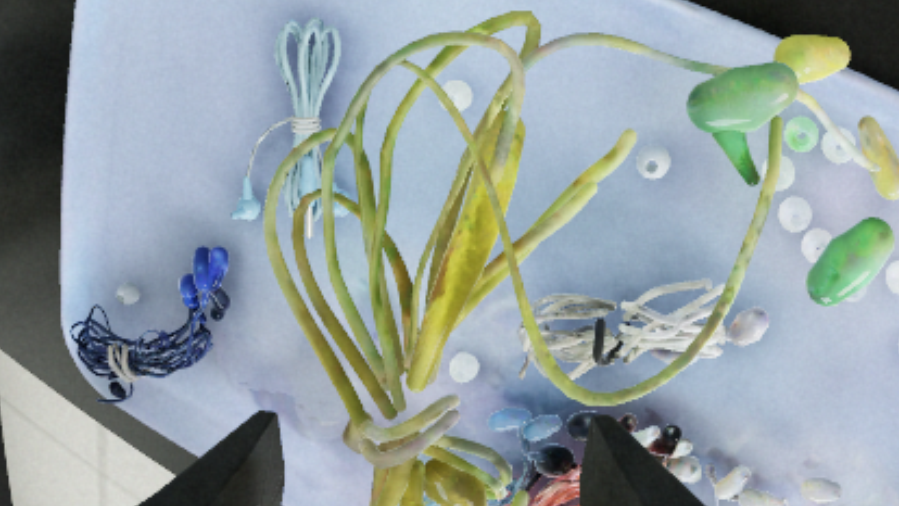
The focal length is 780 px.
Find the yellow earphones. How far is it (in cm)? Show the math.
Position in the image: (400, 478)
Edge pixels: (347, 108), (632, 399)
Apparent size = √((632 - 347)² + (399 - 108)²) = 407 px
True size ≈ 4.7 cm
Distance = focal length · true size / apparent size = 780 · 4.7 / 407 = 9.0 cm
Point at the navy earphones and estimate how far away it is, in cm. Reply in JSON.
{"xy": [205, 268], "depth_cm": 29.9}
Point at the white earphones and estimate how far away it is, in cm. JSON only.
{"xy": [593, 333], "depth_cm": 23.9}
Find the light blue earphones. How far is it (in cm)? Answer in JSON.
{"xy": [307, 61], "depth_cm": 26.0}
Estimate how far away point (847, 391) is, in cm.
23.9
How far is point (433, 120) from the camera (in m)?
0.260
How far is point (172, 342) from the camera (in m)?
0.313
